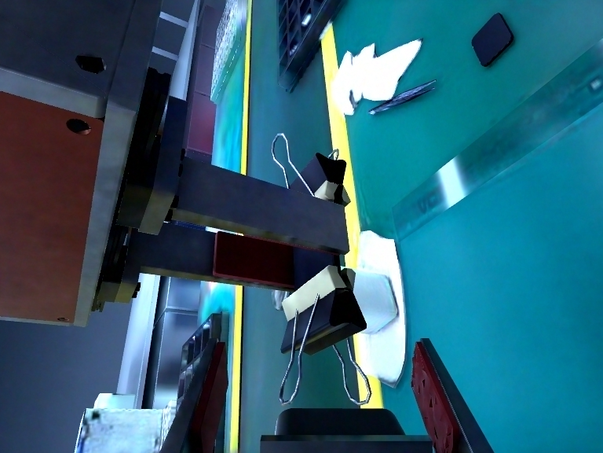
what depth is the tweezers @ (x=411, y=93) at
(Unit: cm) 48.7 centimeters
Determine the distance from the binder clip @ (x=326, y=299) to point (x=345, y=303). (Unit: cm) 0.9 centimeters
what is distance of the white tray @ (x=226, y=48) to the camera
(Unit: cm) 155.1 centimeters
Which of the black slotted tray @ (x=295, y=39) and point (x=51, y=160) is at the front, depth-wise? point (x=51, y=160)
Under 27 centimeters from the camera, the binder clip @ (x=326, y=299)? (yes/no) yes
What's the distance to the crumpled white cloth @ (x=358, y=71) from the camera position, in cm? 60.8 centimeters
